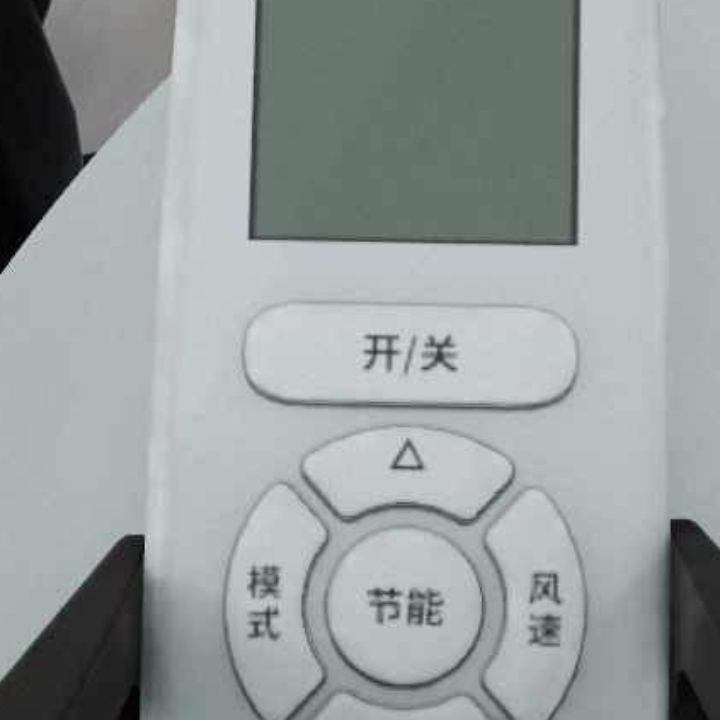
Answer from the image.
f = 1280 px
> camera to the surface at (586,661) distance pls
It's roughly 0.120 meters from the lens.
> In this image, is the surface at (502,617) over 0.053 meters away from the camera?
yes
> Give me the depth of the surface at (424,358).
Depth: 0.123 meters.
